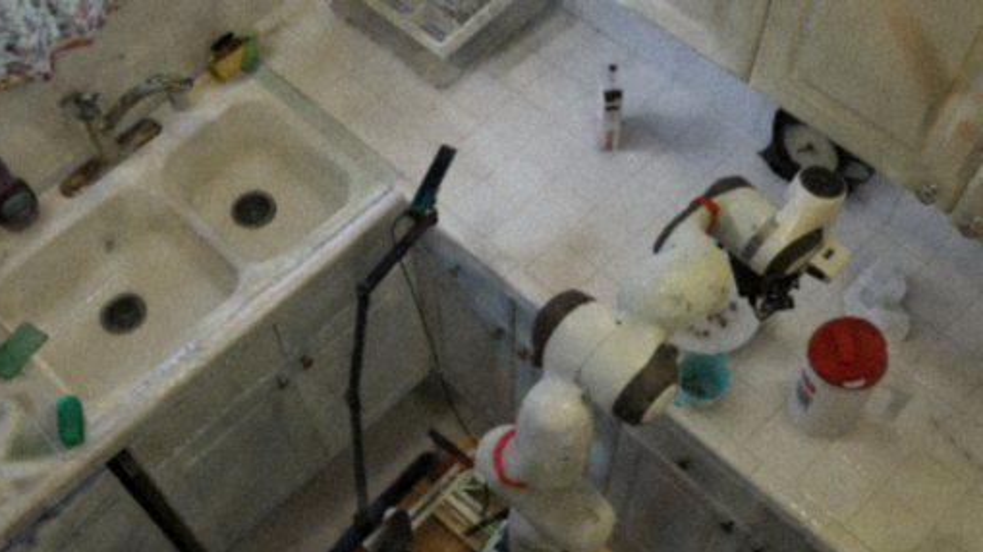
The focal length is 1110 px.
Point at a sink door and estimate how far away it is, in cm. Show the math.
Position in the image: (253, 468)
Edges: (181, 517), (306, 414)
Size in pixels = sqrt((306 - 181)**2 + (517 - 414)**2) = 162 px
Physical size ~ 39.4 cm
Distance from the camera = focal length * physical size / size in pixels = 1110 * 39.4 / 162 = 270.0 cm
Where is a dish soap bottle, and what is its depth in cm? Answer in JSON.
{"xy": [20, 201], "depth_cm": 242.0}
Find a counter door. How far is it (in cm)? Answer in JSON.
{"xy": [640, 483], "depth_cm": 249.9}
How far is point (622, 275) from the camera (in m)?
2.249
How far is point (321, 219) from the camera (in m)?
2.638
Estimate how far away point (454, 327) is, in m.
2.756
